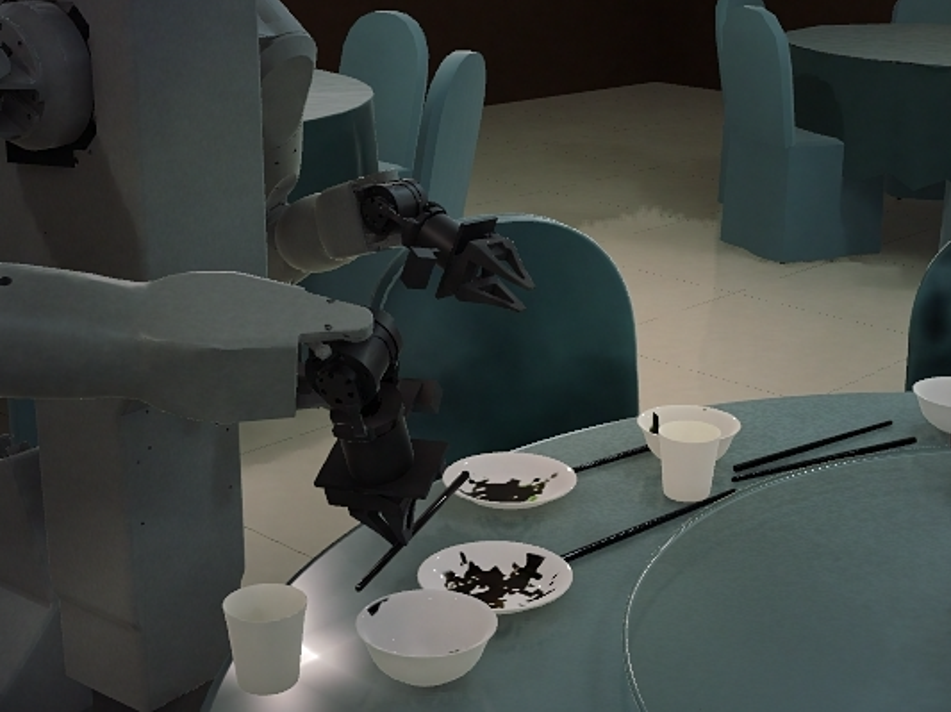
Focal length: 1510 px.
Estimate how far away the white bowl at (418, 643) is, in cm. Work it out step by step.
True size ≈ 10.5 cm
Edge pixels: (360, 637), (490, 637)
Apparent size = 490 - 360 = 130 px
Depth = focal length × true size / apparent size = 1510 × 10.5 / 130 = 122.0 cm
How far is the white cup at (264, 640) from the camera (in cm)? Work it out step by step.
True size ≈ 9.2 cm
Edge pixels: (264, 583), (264, 695)
Apparent size = 695 - 583 = 112 px
Depth = focal length × true size / apparent size = 1510 × 9.2 / 112 = 124.0 cm
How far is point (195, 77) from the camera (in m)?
1.613
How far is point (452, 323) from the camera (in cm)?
209.3
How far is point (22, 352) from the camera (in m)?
1.149
